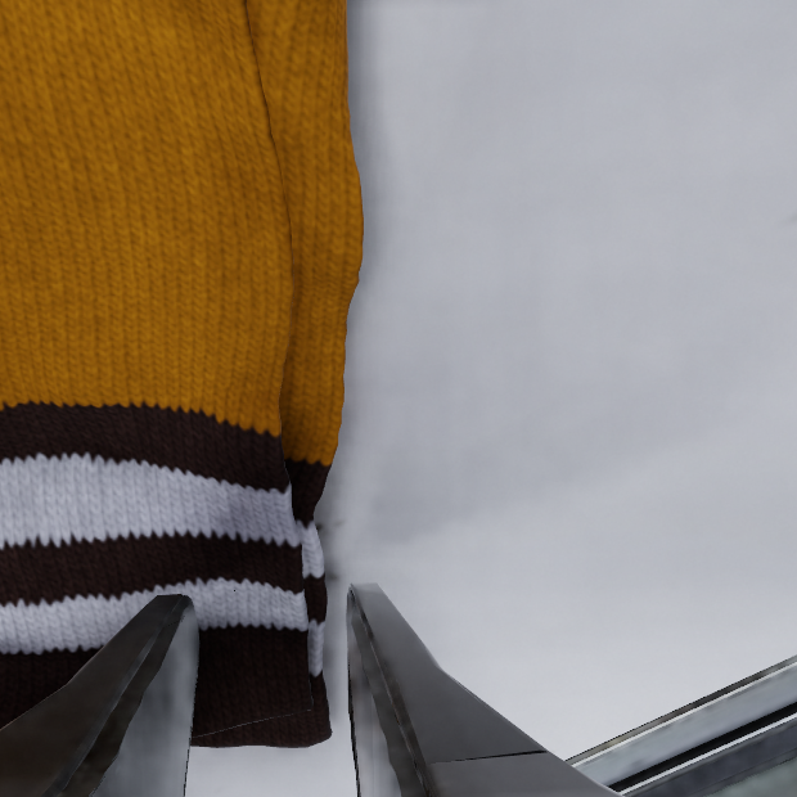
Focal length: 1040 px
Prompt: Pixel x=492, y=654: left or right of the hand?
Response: Right

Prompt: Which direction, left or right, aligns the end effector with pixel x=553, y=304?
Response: Right

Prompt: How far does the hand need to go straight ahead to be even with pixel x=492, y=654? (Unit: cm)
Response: Approximately 0.6 cm

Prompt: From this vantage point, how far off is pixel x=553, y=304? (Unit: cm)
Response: Approximately 14.1 cm

